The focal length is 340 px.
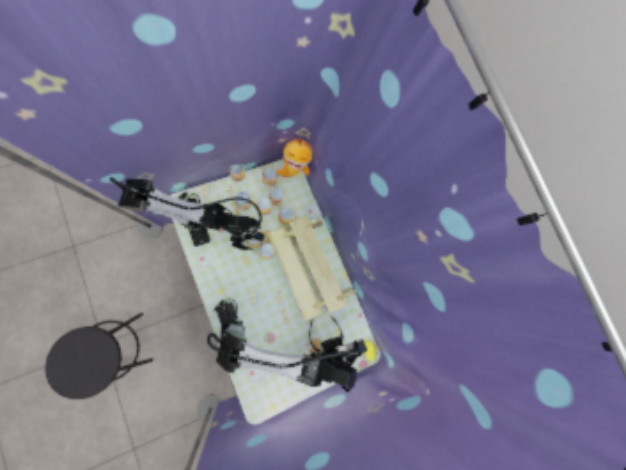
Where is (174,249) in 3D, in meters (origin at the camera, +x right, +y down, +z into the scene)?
(-0.875, 0.072, 2.084)

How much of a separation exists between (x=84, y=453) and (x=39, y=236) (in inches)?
48.53

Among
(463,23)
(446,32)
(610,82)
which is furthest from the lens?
(446,32)

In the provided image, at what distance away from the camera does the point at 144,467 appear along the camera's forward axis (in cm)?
192.0

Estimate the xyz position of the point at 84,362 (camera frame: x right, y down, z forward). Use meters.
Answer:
(-1.038, 0.560, 1.528)

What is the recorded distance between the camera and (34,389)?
1.873m

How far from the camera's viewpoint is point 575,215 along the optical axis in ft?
5.173

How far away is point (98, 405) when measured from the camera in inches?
75.45

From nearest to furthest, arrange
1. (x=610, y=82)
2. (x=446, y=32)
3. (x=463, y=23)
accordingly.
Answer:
(x=463, y=23)
(x=610, y=82)
(x=446, y=32)

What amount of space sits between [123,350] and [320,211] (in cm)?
144.3

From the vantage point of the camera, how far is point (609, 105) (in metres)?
1.275

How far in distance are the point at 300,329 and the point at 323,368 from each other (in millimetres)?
466

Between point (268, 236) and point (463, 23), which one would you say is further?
point (268, 236)

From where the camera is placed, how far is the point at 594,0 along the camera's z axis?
3.883ft

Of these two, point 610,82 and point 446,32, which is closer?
point 610,82

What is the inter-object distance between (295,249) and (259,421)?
68.7 centimetres

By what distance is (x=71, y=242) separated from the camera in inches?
78.38

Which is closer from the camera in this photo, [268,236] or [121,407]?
[268,236]

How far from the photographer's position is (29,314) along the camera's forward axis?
1.910 meters

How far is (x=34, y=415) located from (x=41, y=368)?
9.59 inches

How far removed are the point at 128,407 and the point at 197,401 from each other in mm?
375

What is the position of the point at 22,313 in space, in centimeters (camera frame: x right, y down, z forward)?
(-165.9, 42.6, 190.5)

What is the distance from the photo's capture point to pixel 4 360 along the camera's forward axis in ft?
6.117
